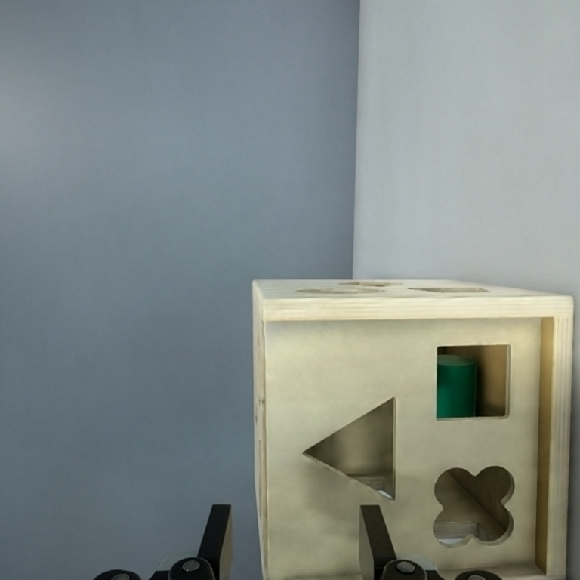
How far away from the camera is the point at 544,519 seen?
0.852ft

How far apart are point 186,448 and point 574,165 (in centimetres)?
62.8

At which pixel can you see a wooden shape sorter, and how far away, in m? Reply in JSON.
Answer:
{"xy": [366, 294], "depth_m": 0.255}

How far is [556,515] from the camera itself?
256mm

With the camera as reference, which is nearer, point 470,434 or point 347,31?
point 470,434

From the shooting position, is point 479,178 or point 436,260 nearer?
point 479,178

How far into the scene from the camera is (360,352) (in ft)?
0.832

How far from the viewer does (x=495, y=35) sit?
322 millimetres

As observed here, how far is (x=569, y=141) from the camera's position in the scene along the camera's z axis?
0.830ft

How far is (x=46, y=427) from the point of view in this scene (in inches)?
28.54

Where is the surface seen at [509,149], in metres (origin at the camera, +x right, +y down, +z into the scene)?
(0.121, -0.078, 0.308)

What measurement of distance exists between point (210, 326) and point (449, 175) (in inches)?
16.18

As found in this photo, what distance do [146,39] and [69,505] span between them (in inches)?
23.73

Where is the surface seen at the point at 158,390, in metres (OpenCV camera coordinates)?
(-0.171, 0.131, 0.729)

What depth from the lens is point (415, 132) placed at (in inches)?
18.31

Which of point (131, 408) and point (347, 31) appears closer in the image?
point (347, 31)

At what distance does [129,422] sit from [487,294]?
1.947 ft

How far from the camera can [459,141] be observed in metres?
0.375
